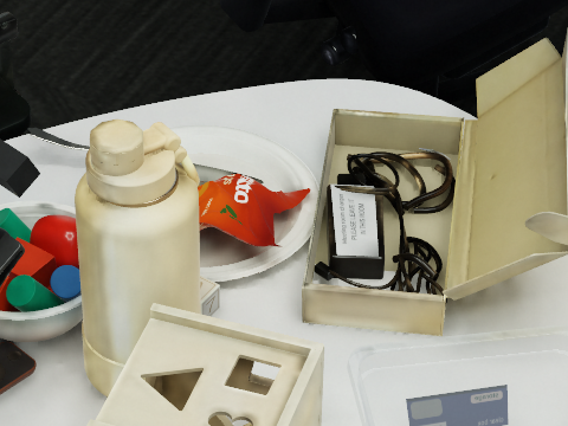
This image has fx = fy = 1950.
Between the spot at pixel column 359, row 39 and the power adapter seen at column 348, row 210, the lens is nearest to the power adapter seen at column 348, row 210.
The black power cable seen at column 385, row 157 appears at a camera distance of 1.9 metres.
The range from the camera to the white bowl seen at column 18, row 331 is 1.6 metres.
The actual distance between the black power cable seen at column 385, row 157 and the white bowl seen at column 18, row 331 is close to 0.4 metres.
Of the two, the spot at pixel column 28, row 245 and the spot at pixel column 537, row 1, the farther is the spot at pixel column 537, row 1.
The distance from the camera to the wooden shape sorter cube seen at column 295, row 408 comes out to 1.4 metres.
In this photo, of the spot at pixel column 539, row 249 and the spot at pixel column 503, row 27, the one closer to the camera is the spot at pixel column 539, row 249.
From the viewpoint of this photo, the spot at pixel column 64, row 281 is 1.6 metres away.
